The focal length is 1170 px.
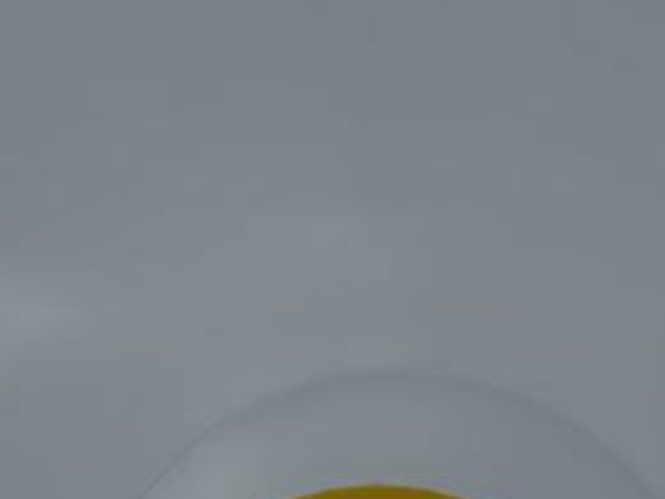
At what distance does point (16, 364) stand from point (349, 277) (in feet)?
0.12

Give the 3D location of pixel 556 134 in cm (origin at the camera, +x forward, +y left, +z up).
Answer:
(10.9, -2.1, 1.1)

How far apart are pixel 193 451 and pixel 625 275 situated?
0.05 metres

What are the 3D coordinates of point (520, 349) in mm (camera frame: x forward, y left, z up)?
(131, -21, -11)

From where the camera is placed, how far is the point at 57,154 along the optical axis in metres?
0.10

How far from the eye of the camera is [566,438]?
0.446 feet

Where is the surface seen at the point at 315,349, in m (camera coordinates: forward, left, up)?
(0.133, 0.002, -0.011)

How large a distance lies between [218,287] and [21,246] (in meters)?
0.02

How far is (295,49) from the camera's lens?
0.10 meters

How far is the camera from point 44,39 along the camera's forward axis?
9.4 centimetres

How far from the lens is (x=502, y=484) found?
0.446ft

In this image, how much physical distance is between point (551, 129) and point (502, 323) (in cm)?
2.9

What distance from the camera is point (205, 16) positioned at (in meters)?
0.10

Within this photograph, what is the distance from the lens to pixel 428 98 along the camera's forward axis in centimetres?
10.7

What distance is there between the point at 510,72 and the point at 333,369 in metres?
0.05

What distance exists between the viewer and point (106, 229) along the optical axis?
11.5 centimetres

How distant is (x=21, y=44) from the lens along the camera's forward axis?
0.308 feet
